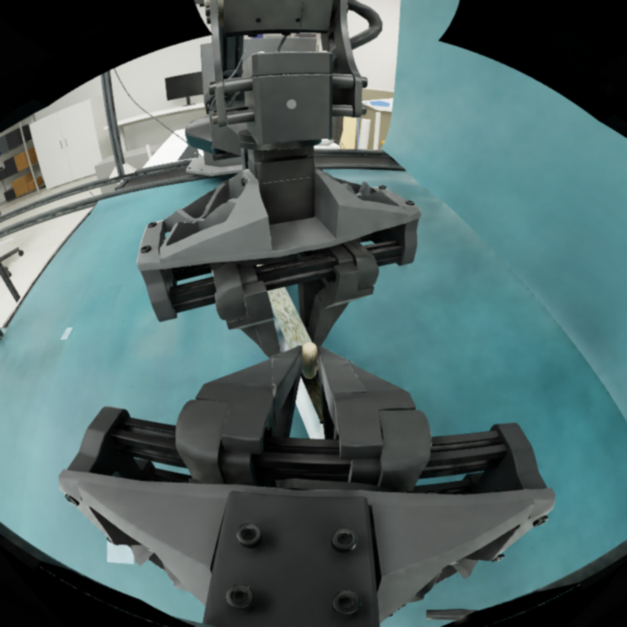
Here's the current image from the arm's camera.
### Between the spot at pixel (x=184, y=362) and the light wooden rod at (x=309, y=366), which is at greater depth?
Of the spot at pixel (x=184, y=362) and the light wooden rod at (x=309, y=366), the camera is farther from the spot at pixel (x=184, y=362).

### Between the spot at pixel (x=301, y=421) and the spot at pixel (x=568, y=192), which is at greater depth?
Of the spot at pixel (x=301, y=421) and the spot at pixel (x=568, y=192), the camera is farther from the spot at pixel (x=568, y=192).

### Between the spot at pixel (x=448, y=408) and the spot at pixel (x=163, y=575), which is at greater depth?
Of the spot at pixel (x=448, y=408) and the spot at pixel (x=163, y=575), the camera is farther from the spot at pixel (x=448, y=408).

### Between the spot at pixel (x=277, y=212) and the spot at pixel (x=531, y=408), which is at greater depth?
Of the spot at pixel (x=277, y=212) and the spot at pixel (x=531, y=408), the camera is farther from the spot at pixel (x=531, y=408).

